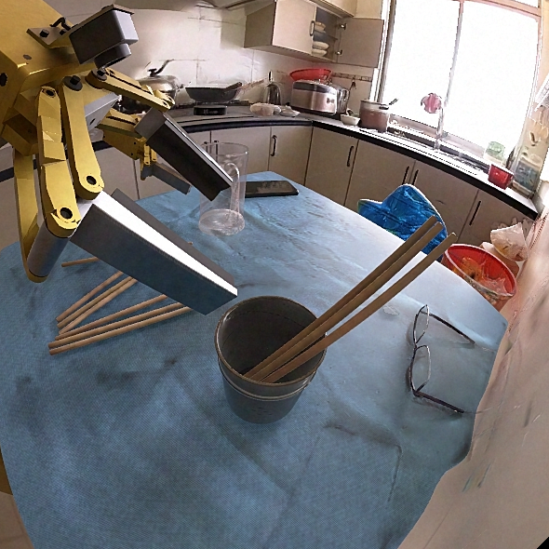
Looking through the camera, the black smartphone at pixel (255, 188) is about 620 millimeters away.
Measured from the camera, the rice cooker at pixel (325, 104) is 1512 millimeters away.
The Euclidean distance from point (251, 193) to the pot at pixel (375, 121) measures 1482 millimeters.
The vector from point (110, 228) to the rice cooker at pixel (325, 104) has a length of 1847 millimeters.
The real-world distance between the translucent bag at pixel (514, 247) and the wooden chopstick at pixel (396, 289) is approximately 1007 millimeters.
